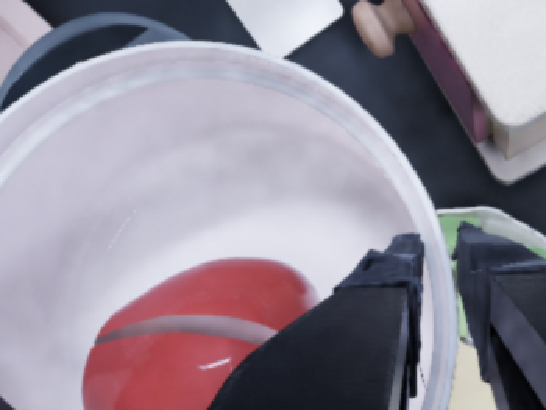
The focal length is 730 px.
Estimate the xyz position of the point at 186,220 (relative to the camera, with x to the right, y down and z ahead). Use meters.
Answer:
(-0.023, 0.004, 0.213)

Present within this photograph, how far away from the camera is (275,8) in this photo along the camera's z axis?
0.349 metres

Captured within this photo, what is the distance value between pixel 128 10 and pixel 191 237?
0.200m

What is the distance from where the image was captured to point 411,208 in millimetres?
146

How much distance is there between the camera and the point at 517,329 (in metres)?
0.100

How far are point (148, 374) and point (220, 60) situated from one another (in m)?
0.067

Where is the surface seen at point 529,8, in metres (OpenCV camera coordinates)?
(0.077, -0.059, 0.209)

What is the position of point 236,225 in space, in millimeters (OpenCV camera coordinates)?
(-10, 5, 208)

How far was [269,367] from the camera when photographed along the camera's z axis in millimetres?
91

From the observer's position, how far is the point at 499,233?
0.293 m

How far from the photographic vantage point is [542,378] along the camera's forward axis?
0.292 feet

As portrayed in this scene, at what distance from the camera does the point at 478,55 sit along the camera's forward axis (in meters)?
0.211

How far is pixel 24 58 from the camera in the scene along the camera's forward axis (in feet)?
0.591

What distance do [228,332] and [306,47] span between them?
0.701 feet

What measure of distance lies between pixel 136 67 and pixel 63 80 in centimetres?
1.5

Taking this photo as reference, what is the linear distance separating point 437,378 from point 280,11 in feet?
0.802

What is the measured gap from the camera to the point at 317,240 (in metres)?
0.201
